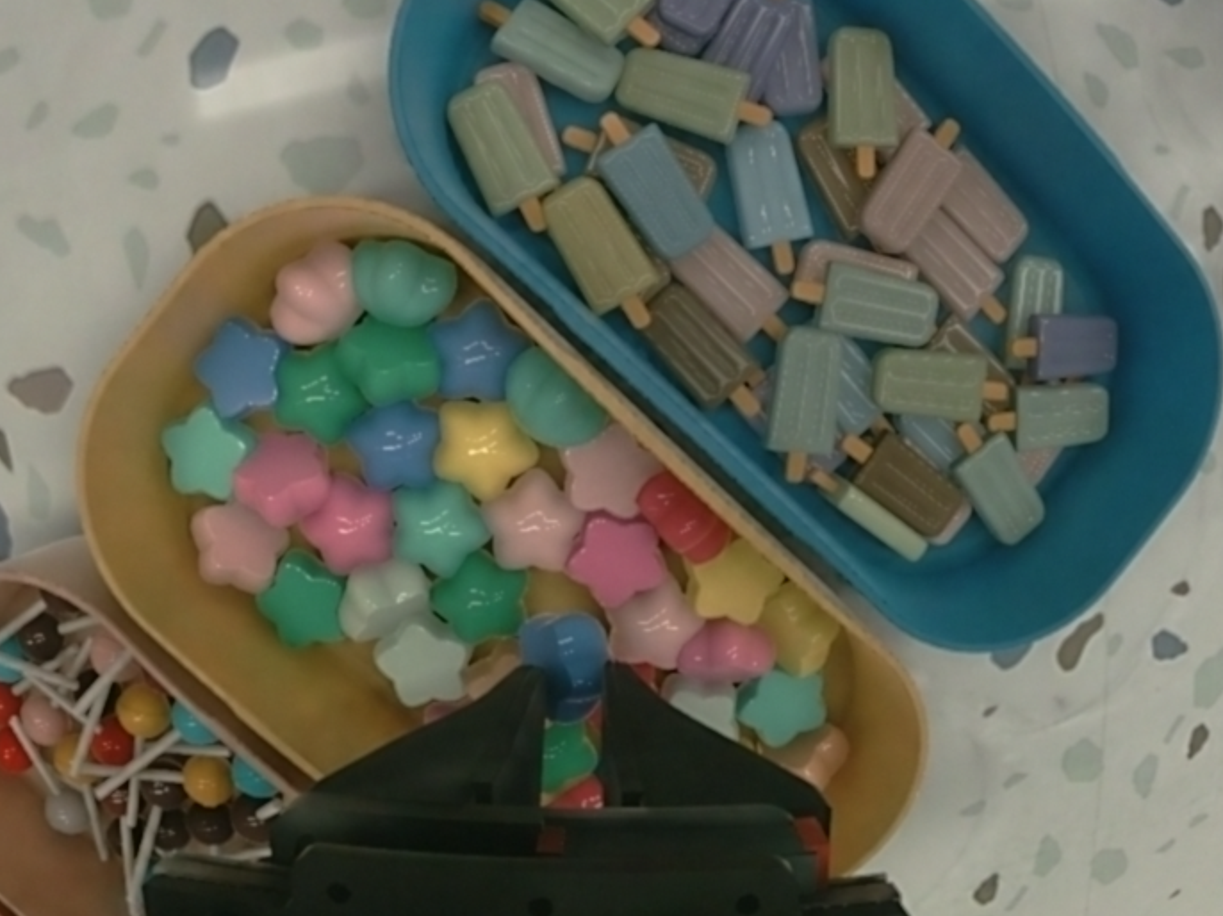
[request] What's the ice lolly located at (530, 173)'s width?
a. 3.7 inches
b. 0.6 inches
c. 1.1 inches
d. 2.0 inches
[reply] b.
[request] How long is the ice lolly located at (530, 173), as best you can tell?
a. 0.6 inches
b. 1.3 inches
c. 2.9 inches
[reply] b.
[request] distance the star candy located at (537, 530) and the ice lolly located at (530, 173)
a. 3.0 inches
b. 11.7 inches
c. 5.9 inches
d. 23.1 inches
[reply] a.
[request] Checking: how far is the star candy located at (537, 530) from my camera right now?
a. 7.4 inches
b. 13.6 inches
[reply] a.
